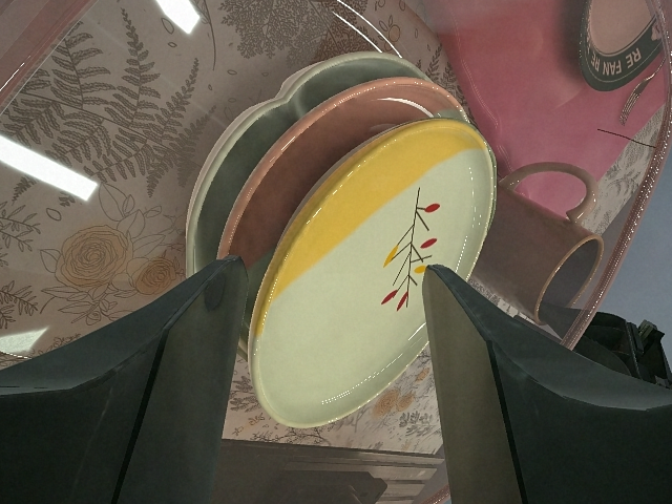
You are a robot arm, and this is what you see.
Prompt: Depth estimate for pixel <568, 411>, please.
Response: 6.4 cm from the camera.

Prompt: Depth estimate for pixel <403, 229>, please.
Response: 36.4 cm from the camera.

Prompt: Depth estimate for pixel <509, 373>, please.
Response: 8.4 cm from the camera.

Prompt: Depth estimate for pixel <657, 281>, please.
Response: 79.3 cm from the camera.

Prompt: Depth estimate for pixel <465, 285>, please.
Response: 12.5 cm from the camera.

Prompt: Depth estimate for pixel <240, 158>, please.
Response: 33.5 cm from the camera.

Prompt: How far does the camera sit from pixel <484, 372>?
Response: Its depth is about 9.4 cm.

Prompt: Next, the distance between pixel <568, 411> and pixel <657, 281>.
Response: I'd say 83.8 cm.

